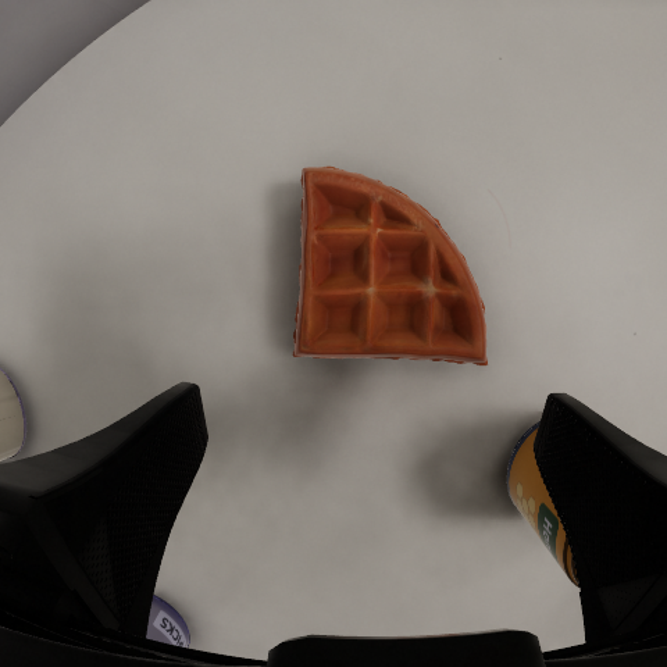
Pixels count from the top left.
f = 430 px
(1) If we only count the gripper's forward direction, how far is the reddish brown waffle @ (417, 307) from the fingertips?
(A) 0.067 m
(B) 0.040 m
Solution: (A)
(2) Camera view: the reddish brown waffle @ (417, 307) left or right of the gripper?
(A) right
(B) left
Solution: (A)
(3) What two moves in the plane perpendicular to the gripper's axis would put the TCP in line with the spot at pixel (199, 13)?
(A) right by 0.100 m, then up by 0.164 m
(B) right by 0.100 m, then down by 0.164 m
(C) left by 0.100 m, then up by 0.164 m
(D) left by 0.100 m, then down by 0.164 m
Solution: (C)
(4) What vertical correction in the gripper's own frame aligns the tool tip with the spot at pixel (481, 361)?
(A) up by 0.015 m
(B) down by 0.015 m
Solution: (B)
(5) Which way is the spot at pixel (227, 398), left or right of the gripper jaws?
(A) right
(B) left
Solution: (B)
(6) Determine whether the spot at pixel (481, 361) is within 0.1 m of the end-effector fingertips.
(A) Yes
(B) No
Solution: (A)
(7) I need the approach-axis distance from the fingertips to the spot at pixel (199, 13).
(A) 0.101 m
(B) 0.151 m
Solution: (B)
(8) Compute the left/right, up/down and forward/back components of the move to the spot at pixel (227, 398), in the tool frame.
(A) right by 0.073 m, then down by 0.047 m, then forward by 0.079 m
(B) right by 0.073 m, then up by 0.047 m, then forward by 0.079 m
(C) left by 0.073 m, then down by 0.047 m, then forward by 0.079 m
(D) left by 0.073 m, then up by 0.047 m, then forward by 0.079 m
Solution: (C)
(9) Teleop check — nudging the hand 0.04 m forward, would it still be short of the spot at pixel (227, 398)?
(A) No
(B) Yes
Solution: (B)
